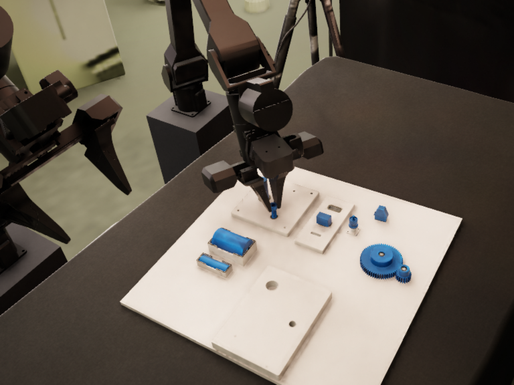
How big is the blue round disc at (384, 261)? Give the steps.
Physical size ≈ 6.2 cm
Endpoints: (360, 261), (402, 261)
Apparent size = 402 - 360 = 42 px
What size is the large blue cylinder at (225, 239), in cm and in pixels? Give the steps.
Physical size ≈ 5.9 cm
Endpoints: (213, 235), (248, 249)
Apparent size = sqrt((248 - 213)^2 + (249 - 235)^2) = 38 px
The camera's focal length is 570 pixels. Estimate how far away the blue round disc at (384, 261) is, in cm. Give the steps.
Depth = focal length * physical size / apparent size = 570 * 6.2 / 42 = 84.1 cm
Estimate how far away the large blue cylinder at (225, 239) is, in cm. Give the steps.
Depth = focal length * physical size / apparent size = 570 * 5.9 / 38 = 88.5 cm
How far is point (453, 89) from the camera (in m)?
1.178
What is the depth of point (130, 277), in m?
0.884
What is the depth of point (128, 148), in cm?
242.0
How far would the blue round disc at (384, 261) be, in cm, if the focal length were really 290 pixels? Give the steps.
Depth = focal length * physical size / apparent size = 290 * 6.2 / 42 = 42.8 cm
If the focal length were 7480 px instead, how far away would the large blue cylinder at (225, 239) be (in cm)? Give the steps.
Depth = focal length * physical size / apparent size = 7480 * 5.9 / 38 = 1161.4 cm
